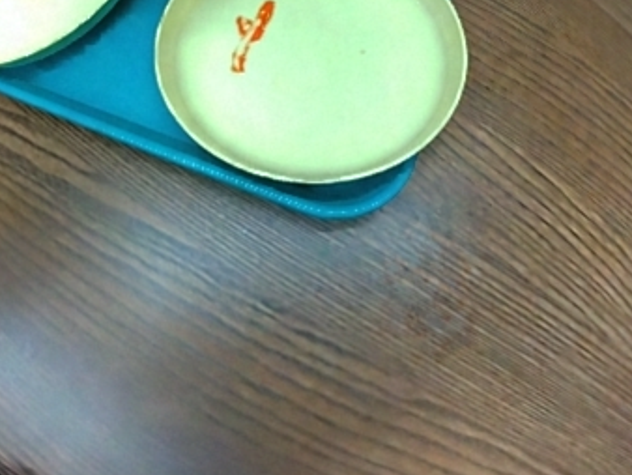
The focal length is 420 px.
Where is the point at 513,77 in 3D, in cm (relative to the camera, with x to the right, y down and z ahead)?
(14.8, -10.6, 26.7)

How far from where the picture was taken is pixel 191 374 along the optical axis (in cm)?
21.4

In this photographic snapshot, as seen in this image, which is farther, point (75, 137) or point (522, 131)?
point (522, 131)

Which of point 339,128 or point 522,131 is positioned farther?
point 522,131

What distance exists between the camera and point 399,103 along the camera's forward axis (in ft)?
0.749

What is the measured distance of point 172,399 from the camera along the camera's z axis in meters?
0.211

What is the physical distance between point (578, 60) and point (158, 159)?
331 millimetres

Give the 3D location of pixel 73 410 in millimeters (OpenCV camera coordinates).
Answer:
(-132, 107, 201)

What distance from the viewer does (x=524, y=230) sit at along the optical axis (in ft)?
0.822

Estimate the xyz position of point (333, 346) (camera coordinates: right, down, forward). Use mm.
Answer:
(11, 60, 226)

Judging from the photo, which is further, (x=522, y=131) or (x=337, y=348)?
(x=522, y=131)

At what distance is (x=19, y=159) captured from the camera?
8.44 inches

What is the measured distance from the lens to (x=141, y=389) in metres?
0.209

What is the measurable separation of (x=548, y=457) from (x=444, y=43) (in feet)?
0.910

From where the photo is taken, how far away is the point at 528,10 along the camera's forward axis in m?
0.280

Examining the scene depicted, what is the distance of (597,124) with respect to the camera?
0.273 m

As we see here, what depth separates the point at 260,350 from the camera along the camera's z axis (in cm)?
22.1

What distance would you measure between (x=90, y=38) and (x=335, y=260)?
21.6 centimetres

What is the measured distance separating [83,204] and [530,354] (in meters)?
0.290

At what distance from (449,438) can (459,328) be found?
0.220 ft

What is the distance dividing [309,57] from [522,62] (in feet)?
0.547
